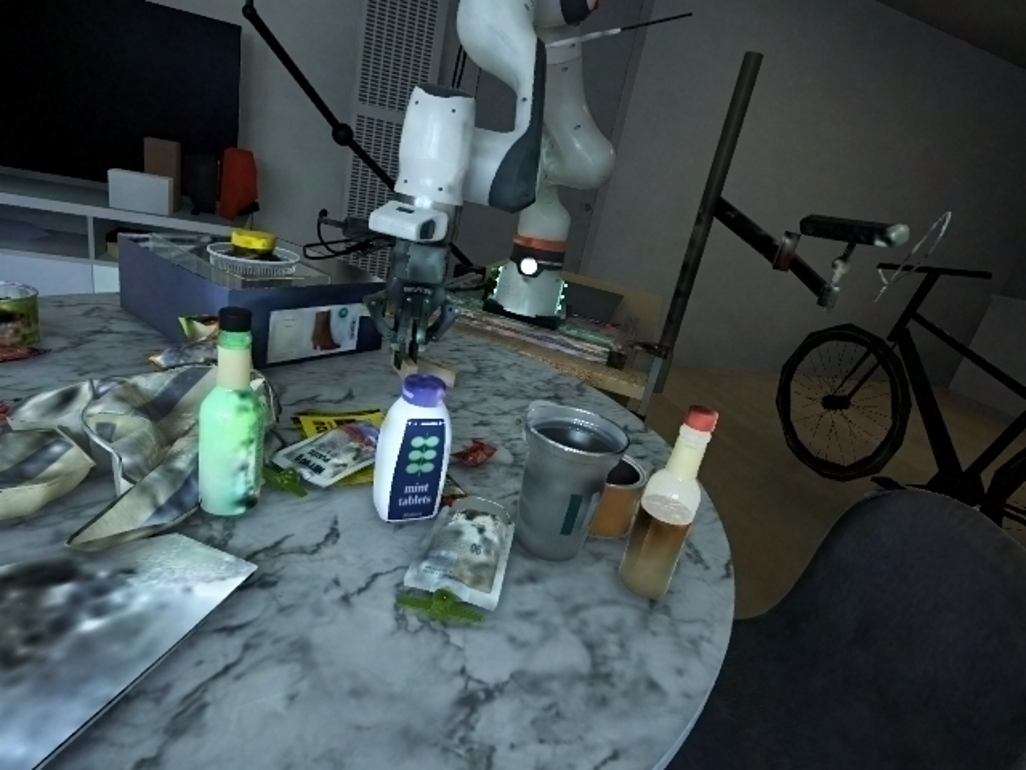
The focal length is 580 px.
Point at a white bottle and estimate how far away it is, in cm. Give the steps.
Position in the image: (409, 474)
Endpoints: (375, 456), (447, 467)
Apparent size = sqrt((447 - 375)**2 + (467 - 456)**2) = 73 px
Real size ~ 6.6 cm
Distance = focal length * real size / apparent size = 580 * 6.6 / 73 = 52.4 cm
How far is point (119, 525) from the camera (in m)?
0.418
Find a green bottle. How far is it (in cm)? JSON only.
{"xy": [234, 469], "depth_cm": 48.1}
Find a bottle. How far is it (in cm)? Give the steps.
Position in the image: (653, 541)
Endpoints: (641, 501), (692, 521)
Apparent size = sqrt((692 - 641)**2 + (521 - 501)**2) = 55 px
Real size ~ 4.4 cm
Distance = focal length * real size / apparent size = 580 * 4.4 / 55 = 46.4 cm
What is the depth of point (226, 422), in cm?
46.3
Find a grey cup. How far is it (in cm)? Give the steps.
Position in the image: (574, 494)
Endpoints: (566, 561), (578, 409)
Apparent size = sqrt((578 - 566)**2 + (561 - 409)**2) = 152 px
Real size ~ 14.2 cm
Distance = focal length * real size / apparent size = 580 * 14.2 / 152 = 54.2 cm
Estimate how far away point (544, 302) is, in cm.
128.4
